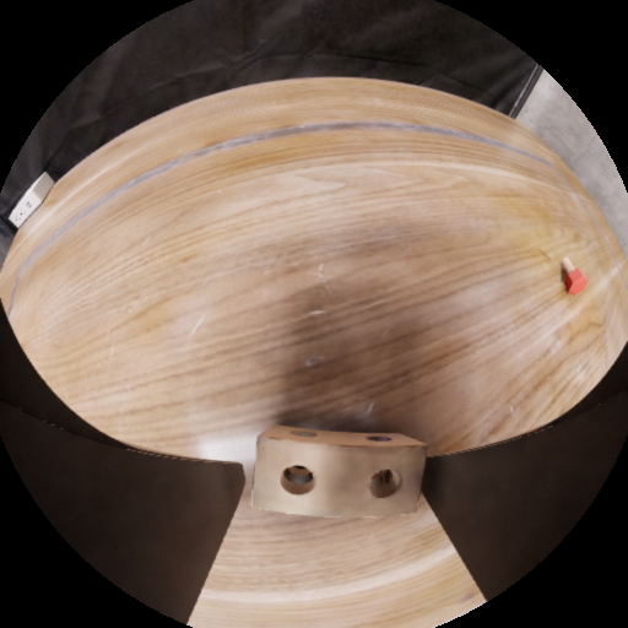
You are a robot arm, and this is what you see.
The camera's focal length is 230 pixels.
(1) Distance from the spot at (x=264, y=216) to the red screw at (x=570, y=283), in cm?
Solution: approx. 26.8 centimetres
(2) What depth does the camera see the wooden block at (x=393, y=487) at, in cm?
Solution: approx. 6.5 centimetres
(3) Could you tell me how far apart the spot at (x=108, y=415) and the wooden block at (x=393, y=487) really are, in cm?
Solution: approx. 15.9 centimetres
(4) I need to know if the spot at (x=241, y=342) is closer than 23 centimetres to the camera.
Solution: yep
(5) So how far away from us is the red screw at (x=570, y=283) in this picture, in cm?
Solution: approx. 11.4 centimetres
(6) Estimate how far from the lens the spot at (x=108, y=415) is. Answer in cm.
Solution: approx. 9.3 centimetres
